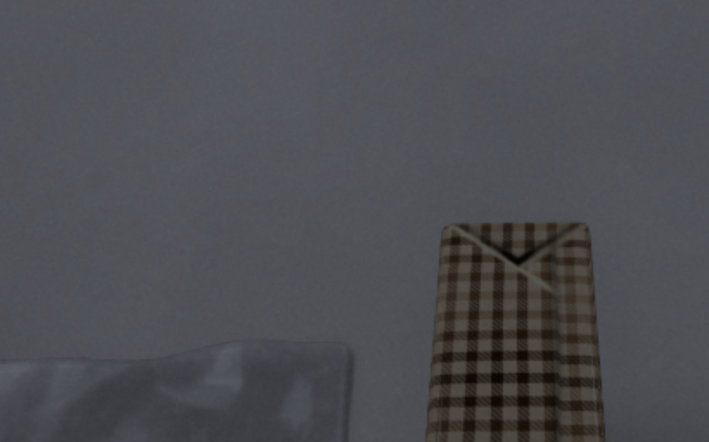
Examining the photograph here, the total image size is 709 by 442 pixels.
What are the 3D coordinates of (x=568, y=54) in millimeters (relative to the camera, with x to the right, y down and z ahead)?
(98, -77, 349)

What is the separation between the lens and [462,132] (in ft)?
1.077

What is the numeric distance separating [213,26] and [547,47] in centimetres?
16.2

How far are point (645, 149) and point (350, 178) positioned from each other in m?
0.120

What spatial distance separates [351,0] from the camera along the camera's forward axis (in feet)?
1.311

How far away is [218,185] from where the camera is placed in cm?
33.2

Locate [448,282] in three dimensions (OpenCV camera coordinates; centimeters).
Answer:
(1.9, 1.2, 15.2)

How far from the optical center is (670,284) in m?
0.263

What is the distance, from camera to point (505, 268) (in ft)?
0.496

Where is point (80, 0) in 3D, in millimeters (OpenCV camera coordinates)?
(-133, -113, 431)

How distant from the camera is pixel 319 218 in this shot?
31.2 cm

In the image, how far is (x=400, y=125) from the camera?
1.105 ft

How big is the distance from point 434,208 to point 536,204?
39mm

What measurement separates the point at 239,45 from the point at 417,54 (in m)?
0.085

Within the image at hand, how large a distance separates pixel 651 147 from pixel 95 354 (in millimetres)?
216

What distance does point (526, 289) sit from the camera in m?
0.147

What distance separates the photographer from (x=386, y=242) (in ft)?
0.979
